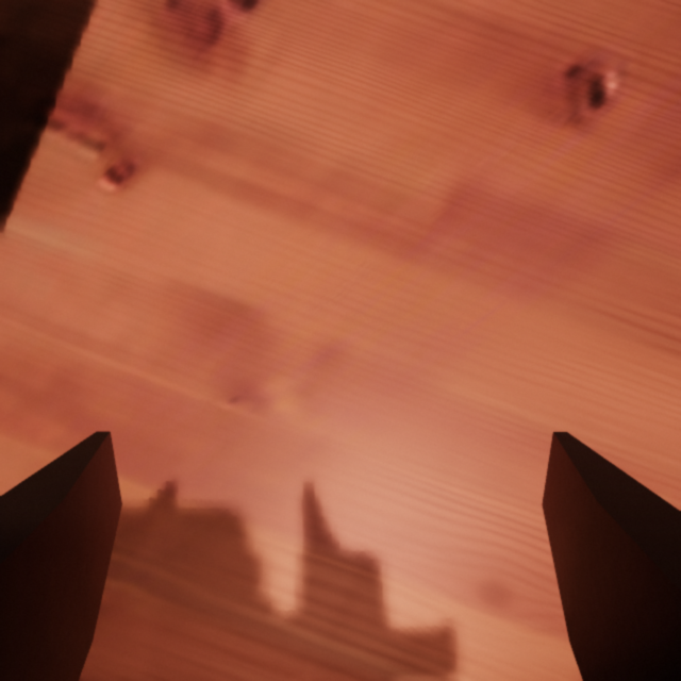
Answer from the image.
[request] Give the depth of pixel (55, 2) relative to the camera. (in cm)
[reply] about 39.8cm
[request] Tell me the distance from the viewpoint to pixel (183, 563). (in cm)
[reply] about 33.6cm
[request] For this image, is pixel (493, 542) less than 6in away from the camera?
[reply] no
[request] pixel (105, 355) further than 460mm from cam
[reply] no
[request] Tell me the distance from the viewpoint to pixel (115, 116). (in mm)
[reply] about 385mm
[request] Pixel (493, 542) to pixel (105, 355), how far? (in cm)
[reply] about 19.4cm
